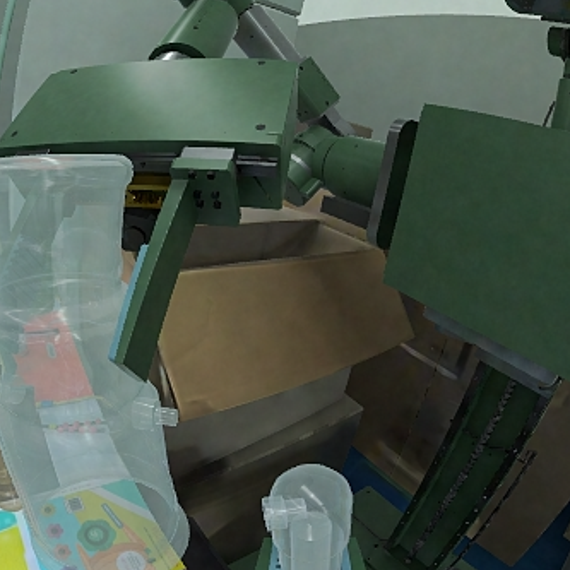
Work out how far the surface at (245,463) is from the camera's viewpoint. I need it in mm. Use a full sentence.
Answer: Measured from the camera, the surface at (245,463) is 707 mm away.
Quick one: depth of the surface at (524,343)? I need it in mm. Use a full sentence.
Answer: The z-distance from the camera to the surface at (524,343) is 312 mm.
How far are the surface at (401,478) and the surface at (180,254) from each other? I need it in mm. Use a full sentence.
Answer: Measured point to point, the surface at (401,478) and the surface at (180,254) are 1472 mm apart.
